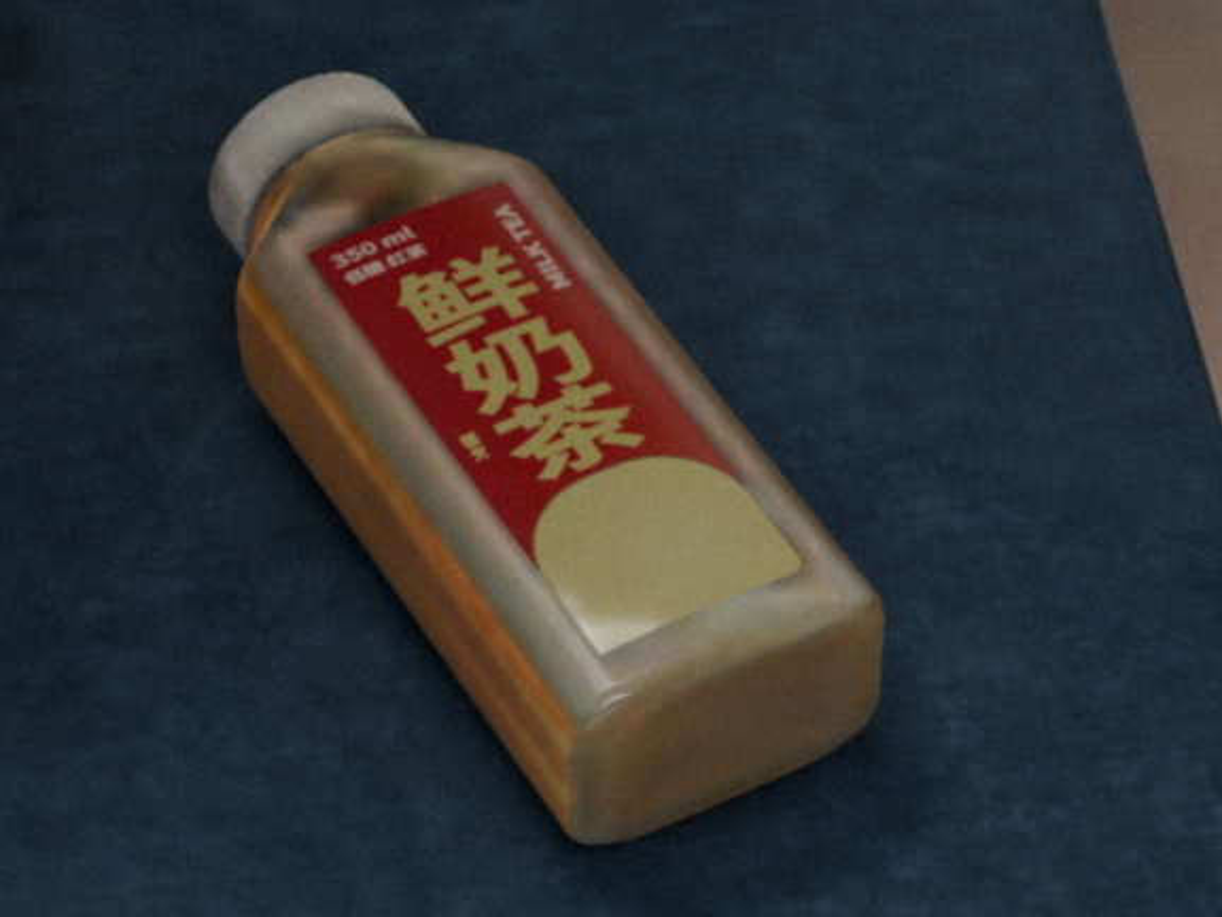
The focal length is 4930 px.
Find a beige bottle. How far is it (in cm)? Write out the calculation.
Location: (537, 451)
Endpoints: (388, 581), (694, 365)
Size in the image = √((694 − 388)² + (581 − 365)²) = 375 px
True size ≈ 6.5 cm
Distance from the camera = focal length × true size / size in the image = 4930 × 6.5 / 375 = 85.5 cm
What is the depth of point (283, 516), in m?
0.89
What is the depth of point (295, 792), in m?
0.84
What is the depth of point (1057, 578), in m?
0.88
